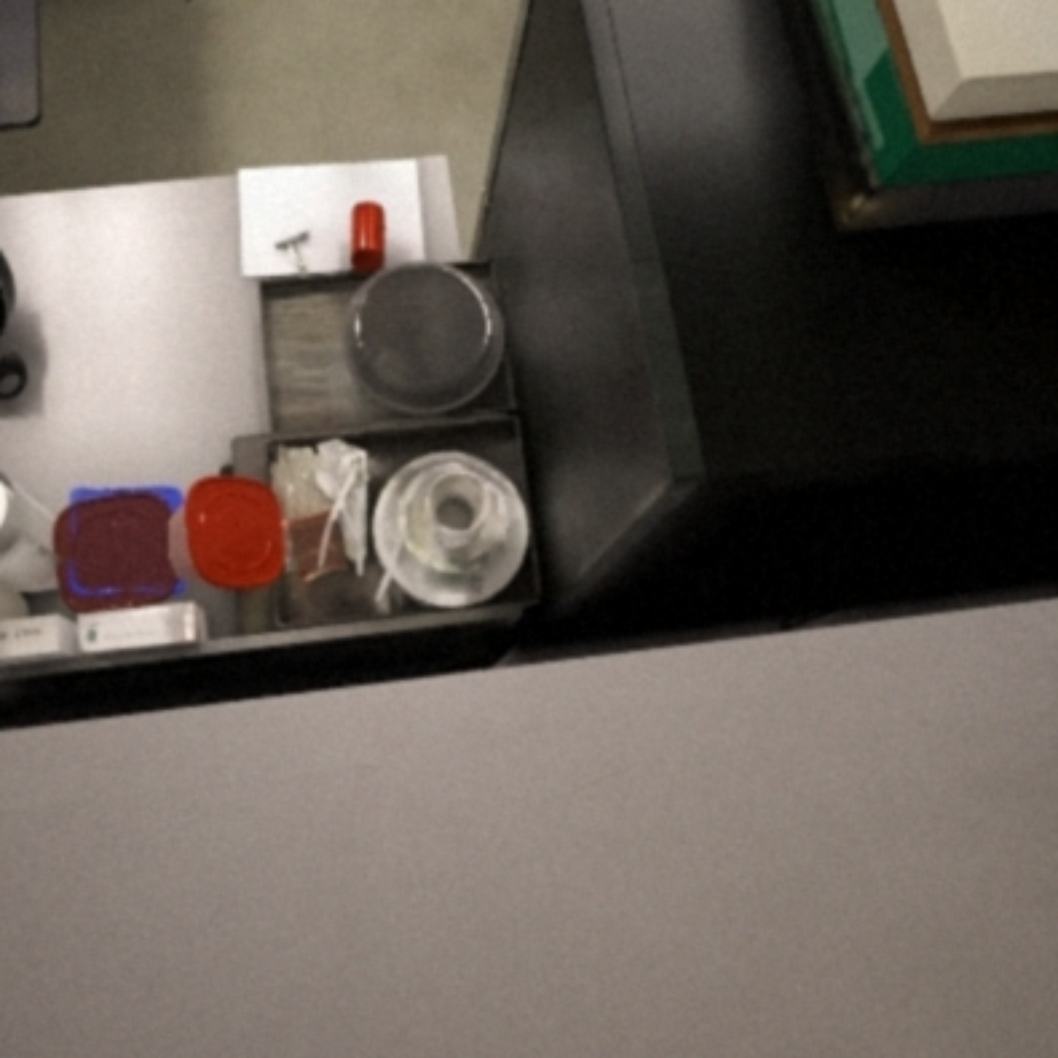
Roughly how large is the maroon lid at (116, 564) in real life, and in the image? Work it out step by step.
True size ≈ 16.6 cm
Edges: (110, 495), (121, 610)
Size in the image = sqrt((121 - 110)^2 + (610 - 495)^2) = 116 px
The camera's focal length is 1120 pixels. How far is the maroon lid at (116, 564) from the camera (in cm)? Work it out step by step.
Depth = focal length * true size / size in the image = 1120 * 16.6 / 116 = 160.3 cm
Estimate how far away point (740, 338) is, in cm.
102.1
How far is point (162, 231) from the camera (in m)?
1.868
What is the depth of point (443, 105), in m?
3.021
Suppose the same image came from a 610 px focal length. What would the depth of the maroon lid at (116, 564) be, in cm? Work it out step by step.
Depth = focal length * true size / size in the image = 610 * 16.6 / 116 = 87.3 cm
